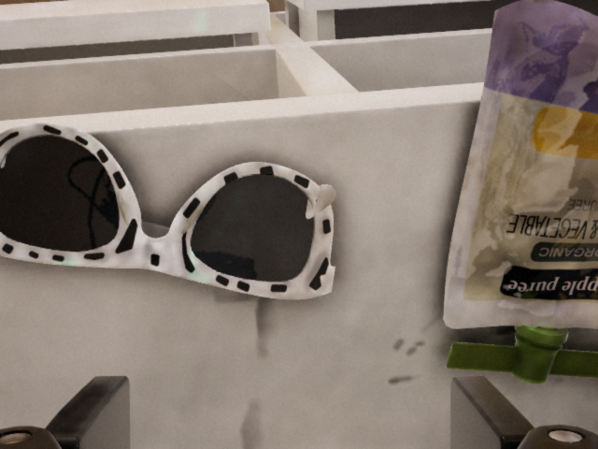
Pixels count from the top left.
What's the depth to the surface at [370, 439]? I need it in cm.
28.0 centimeters.
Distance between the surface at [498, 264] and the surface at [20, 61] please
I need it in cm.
Around 55.5 centimeters.
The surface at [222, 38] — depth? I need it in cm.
I'd estimate 67.3 centimeters.
